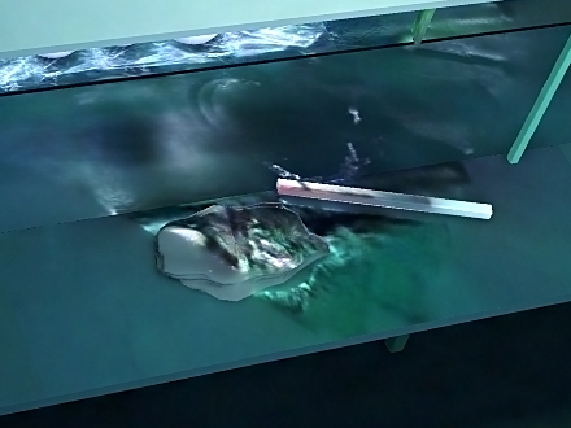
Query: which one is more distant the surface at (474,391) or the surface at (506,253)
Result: The surface at (474,391)
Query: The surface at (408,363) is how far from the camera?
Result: Approx. 5.1 metres
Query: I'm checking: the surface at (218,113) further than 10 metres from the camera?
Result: No
